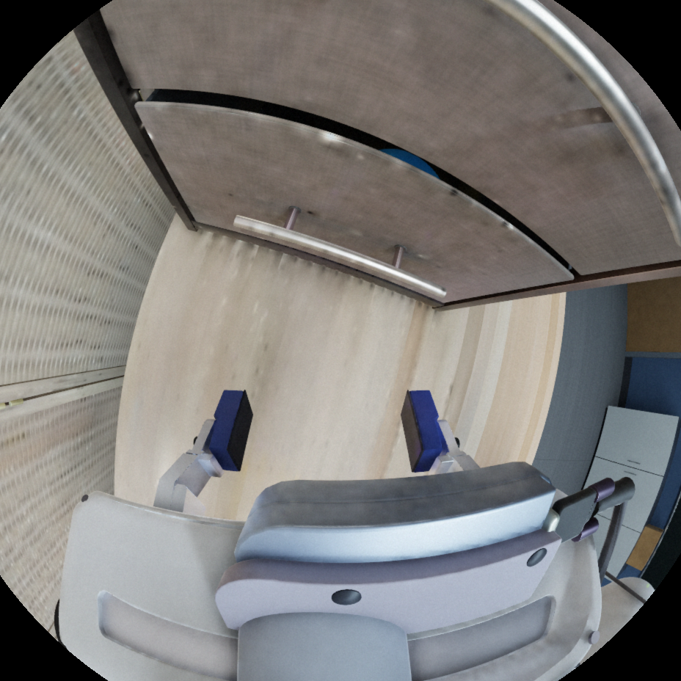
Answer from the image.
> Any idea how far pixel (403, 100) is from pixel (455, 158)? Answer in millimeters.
42mm
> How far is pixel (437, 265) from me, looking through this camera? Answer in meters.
0.249m
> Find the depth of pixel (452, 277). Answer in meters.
0.267m
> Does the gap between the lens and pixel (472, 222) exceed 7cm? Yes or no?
Yes
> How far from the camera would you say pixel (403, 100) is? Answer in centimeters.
8.8cm
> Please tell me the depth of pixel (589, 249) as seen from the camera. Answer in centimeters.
12.8cm
